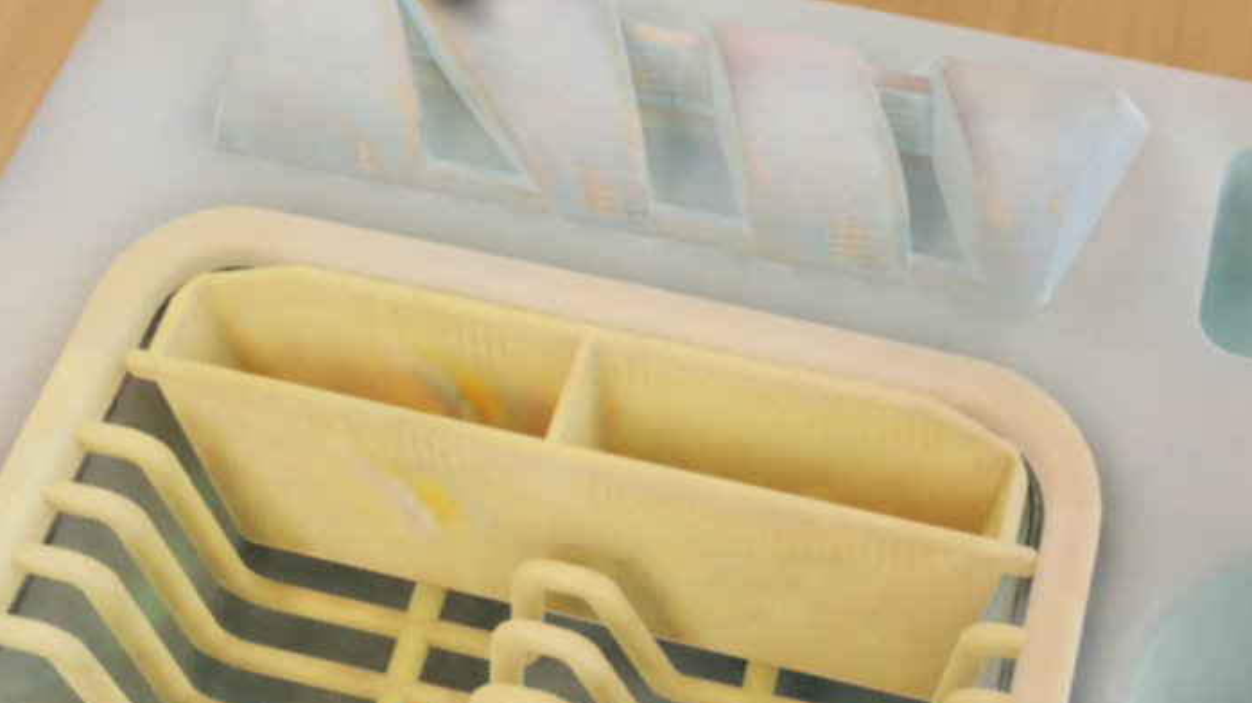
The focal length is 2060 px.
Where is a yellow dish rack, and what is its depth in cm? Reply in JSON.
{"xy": [277, 386], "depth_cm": 25.8}
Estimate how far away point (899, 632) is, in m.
0.27
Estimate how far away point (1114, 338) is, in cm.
27.1
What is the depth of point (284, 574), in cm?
30.7
